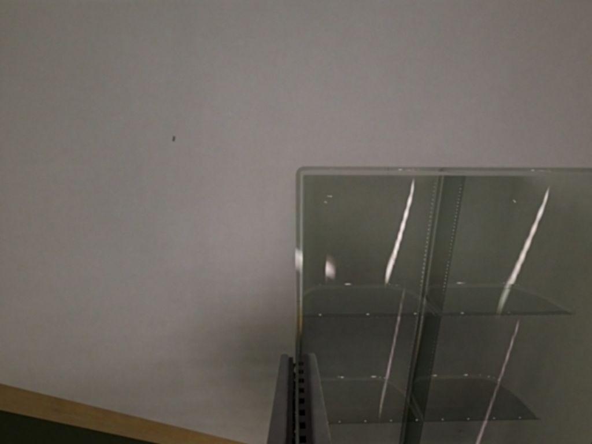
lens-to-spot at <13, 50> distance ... 12 cm
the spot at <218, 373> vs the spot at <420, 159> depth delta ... 4 cm
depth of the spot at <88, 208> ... 14 cm
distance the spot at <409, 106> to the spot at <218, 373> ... 20 cm
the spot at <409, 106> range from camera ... 12 cm
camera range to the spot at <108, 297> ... 15 cm
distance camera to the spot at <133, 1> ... 11 cm
